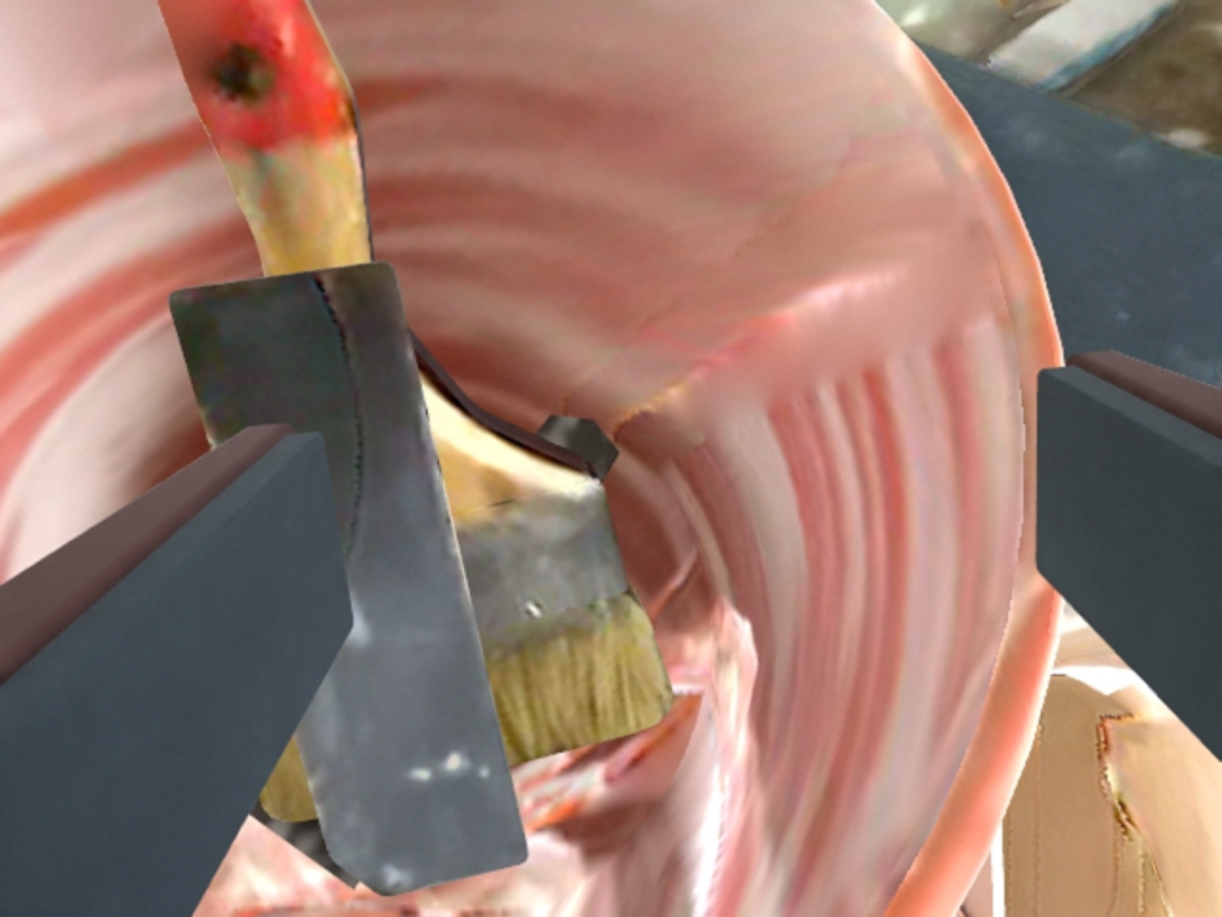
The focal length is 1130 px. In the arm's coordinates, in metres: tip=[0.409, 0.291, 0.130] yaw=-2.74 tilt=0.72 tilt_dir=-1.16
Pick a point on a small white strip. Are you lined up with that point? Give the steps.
Small white strip: at (1070, 31)
Where the gripper would land if lowered straight down: (695, 776)
Offset right in the image ≈ 0.146 m
Offset up in the image ≈ 0.232 m
Image right, in the arm's axes = (cos(yaw), sin(yaw)) = (cos(-2.74), sin(-2.74)) = (-0.920, -0.391)
Image up, in the arm's axes = (-sin(yaw), cos(yaw)) = (0.391, -0.920)
Move = offset right · image right + offset up · image up = 0.146 · (-0.920, -0.391) + 0.232 · (0.391, -0.920) = (-0.044, -0.271) m
Goal = tip + move = (0.409, 0.291) + (-0.044, -0.271) = (0.365, 0.020) m
Length of the move = √((-0.044)² + (-0.271)²) = 0.275 m
Lined up (within 0.02 m)? 0.275 ≥ 0.02, so no
